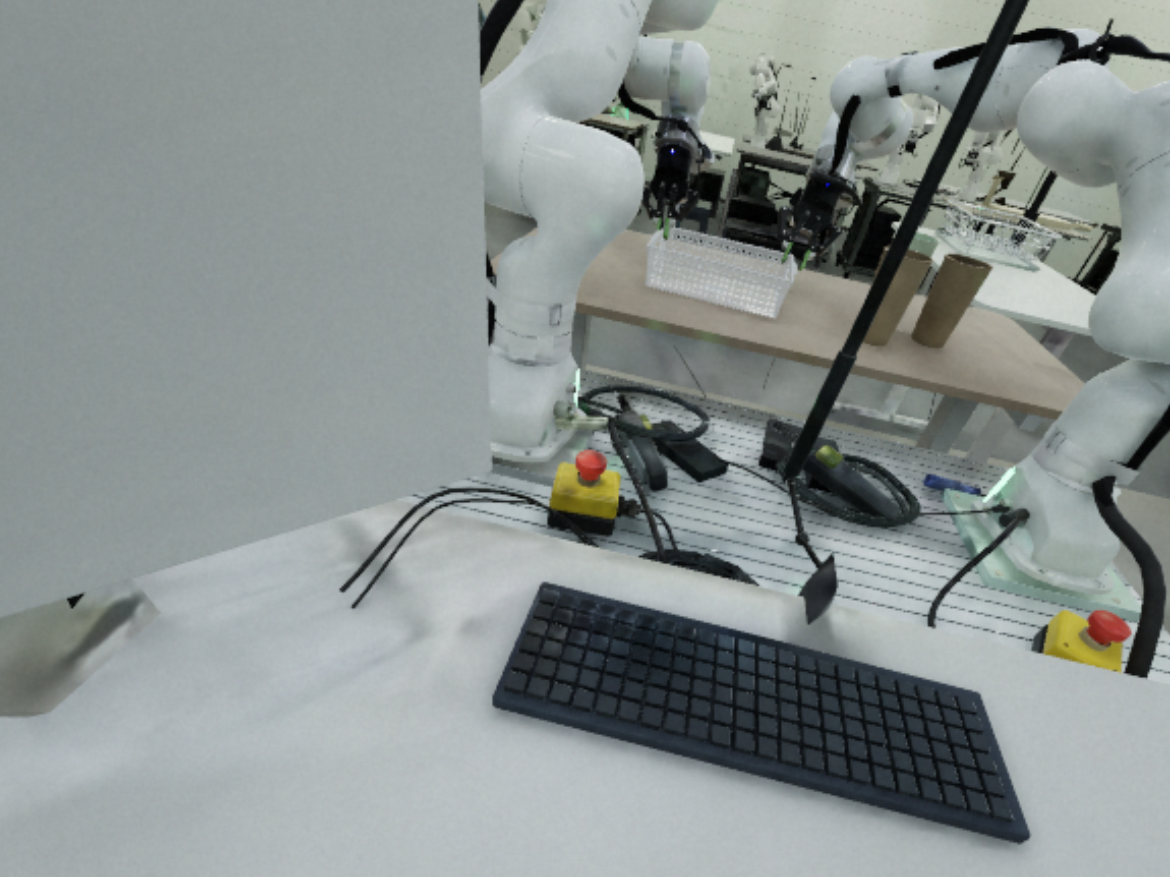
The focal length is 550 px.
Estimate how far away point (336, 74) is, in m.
0.278
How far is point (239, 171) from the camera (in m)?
0.274
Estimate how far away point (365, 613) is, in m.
0.505
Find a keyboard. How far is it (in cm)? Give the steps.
Pixel: (709, 711)
Endpoints: (514, 642), (1006, 770)
Size in pixels = sqrt((1006 - 514)^2 + (770 - 642)^2) = 508 px
Real size ≈ 43.1 cm
Distance from the camera = focal length * real size / size in pixels = 550 * 43.1 / 508 = 46.7 cm
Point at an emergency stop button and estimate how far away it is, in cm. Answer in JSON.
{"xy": [1095, 631], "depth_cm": 63.1}
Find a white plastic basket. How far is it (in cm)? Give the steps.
Pixel: (737, 302)
Endpoints: (649, 253), (791, 288)
Size in pixels = sqrt((791 - 649)^2 + (288 - 253)^2) = 146 px
Real size ≈ 27.7 cm
Distance from the camera = focal length * real size / size in pixels = 550 * 27.7 / 146 = 104.3 cm
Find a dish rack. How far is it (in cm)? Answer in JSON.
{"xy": [957, 243], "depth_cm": 228.5}
